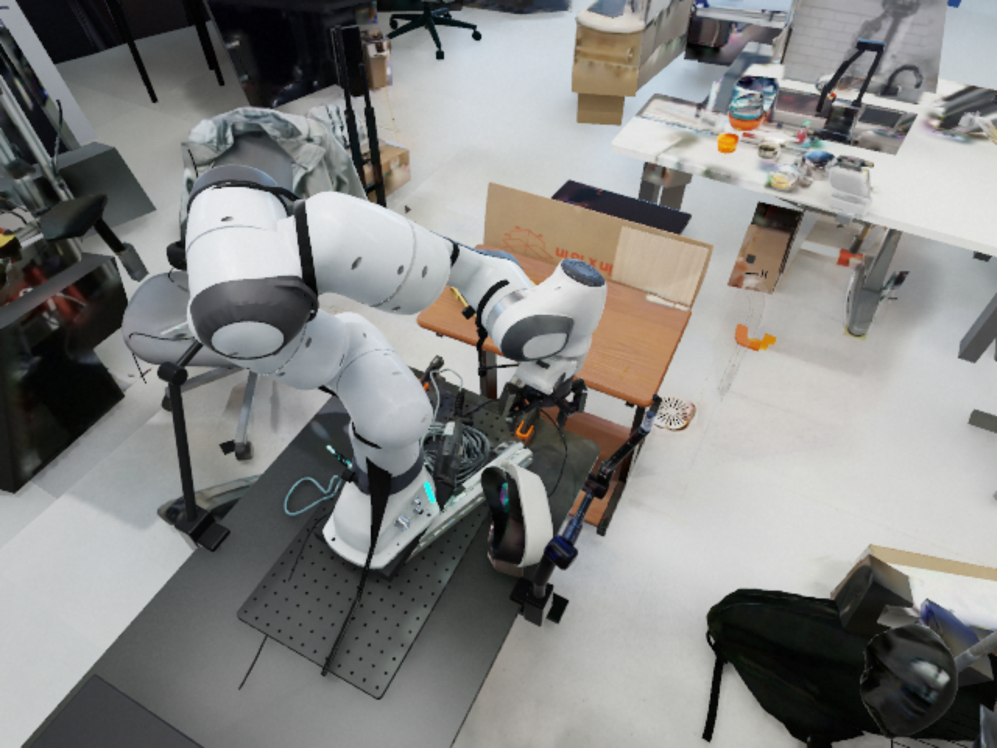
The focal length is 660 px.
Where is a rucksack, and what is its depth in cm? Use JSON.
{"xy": [784, 661], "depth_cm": 167.1}
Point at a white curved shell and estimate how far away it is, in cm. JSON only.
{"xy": [522, 521], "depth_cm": 111.7}
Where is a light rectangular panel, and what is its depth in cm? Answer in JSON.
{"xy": [670, 261], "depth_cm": 159.4}
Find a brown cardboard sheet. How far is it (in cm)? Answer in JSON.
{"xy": [588, 232], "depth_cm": 166.1}
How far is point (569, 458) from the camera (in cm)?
138.1
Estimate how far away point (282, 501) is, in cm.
131.7
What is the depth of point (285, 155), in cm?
174.5
